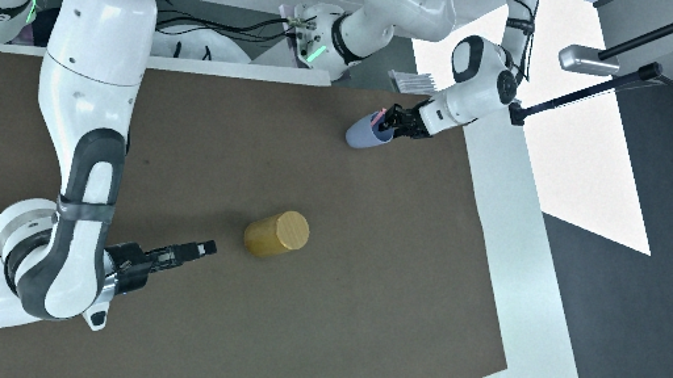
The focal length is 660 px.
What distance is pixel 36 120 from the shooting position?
1.204 meters

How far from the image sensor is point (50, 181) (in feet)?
3.929

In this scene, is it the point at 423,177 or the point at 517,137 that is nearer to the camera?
the point at 423,177

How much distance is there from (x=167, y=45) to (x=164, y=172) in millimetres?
1026

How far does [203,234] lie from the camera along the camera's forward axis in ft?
4.479

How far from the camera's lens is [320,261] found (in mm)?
1537

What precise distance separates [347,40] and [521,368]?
1.059 meters

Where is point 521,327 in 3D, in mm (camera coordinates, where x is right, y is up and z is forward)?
(545, -410, 1951)

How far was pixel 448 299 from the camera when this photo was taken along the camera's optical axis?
1775 mm

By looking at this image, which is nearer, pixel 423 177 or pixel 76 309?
pixel 76 309

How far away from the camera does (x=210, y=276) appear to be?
4.450 feet

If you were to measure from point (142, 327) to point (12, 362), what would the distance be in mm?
229

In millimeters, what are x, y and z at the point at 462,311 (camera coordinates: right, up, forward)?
(342, -335, 1799)

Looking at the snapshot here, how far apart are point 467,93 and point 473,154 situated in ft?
2.015

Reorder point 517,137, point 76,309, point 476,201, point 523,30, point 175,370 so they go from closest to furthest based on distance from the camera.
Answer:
point 76,309 → point 175,370 → point 523,30 → point 476,201 → point 517,137

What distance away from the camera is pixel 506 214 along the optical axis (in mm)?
2015

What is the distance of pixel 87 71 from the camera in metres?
0.731

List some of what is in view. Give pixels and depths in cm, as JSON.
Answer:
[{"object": "brown bamboo cup", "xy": [292, 235], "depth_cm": 134.3}]
